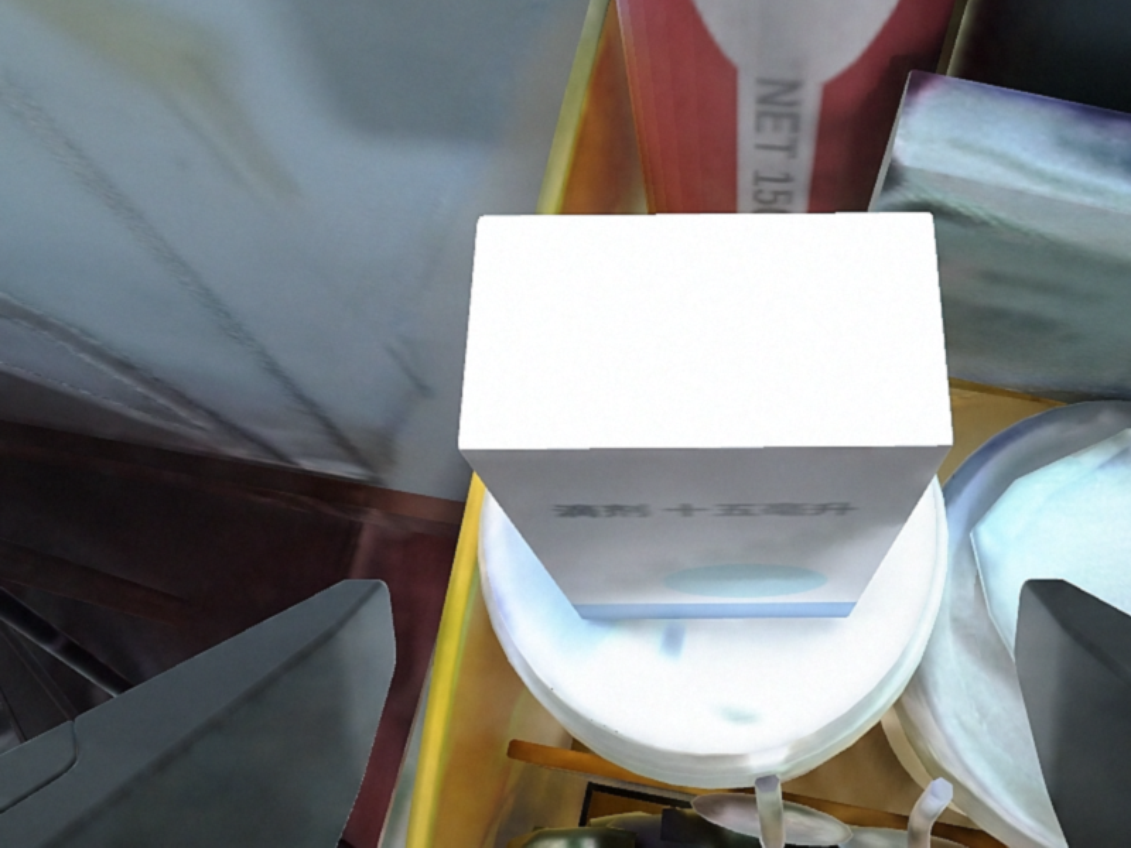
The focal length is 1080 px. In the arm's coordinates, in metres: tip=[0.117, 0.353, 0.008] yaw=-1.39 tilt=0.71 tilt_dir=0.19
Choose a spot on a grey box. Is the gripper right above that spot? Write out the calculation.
Grey box: pixel (1065, 201)
Going straight down, the gripper lands at: (711, 690)
Offset right in the picture: about 0.054 m
Offset up in the picture: about 0.068 m
Picture right, in the arm's axes = (cos(yaw), sin(yaw)) = (cos(-1.39), sin(-1.39)) = (0.180, -0.984)
Picture up, in the arm's axes = (-sin(yaw), cos(yaw)) = (0.984, 0.180)
Move = offset right * picture right + offset up * picture up = 0.054 * (0.180, -0.984) + 0.068 * (0.984, 0.180) = (0.077, -0.041) m
Goal = tip + move = (0.117, 0.353) + (0.077, -0.041) = (0.194, 0.312) m
Distance to move = sqrt(0.077^2 + (-0.041)^2) = 0.087 m
Lined up (within 0.02 m)? 0.087 >= 0.02, so no
